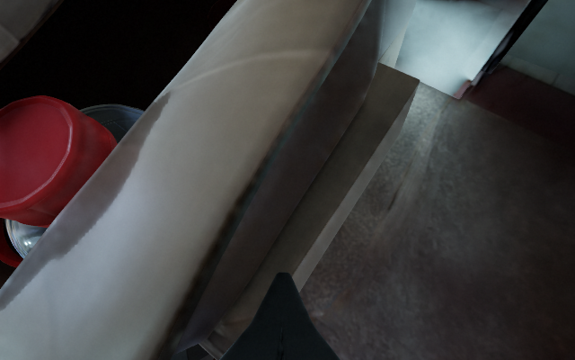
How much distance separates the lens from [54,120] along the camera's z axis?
0.239 meters

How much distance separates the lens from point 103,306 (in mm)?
74

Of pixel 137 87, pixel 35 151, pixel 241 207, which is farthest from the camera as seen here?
pixel 137 87

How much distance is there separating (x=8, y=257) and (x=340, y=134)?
0.487 meters

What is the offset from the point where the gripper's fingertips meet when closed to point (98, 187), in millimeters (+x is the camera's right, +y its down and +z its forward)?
(-91, -35, 36)

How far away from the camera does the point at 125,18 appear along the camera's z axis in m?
0.406

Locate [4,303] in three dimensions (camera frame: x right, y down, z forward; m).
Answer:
(-0.131, 0.057, 0.135)

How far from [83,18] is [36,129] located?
0.211m

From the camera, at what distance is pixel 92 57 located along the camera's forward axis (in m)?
0.393

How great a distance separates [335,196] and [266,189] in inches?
8.32

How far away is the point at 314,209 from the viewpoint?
0.546 meters

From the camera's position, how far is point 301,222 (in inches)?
21.29

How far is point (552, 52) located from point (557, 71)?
0.093m

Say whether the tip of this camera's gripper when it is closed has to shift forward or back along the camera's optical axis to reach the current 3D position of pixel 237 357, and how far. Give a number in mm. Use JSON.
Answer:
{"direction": "back", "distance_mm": 49}

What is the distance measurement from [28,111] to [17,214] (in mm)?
89

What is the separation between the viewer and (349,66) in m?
0.409

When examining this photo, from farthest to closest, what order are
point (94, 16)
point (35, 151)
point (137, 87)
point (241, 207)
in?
point (137, 87) → point (94, 16) → point (35, 151) → point (241, 207)

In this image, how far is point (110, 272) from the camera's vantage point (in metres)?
0.082

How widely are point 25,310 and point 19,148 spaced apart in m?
0.181

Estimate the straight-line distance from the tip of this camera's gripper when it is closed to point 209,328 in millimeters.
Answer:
436

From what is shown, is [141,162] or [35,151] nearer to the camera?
[141,162]

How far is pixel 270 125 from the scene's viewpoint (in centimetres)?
6.7

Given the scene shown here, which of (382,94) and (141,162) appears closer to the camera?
(141,162)

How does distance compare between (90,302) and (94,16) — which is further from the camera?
(94,16)

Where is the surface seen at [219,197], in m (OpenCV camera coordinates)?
(-0.015, 0.004, 0.064)

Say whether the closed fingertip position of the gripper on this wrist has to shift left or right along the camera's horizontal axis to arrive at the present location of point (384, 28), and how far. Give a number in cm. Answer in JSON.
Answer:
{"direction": "right", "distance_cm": 26.6}

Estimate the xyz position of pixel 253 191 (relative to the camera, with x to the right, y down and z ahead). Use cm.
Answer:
(-0.7, 0.2, 6.4)
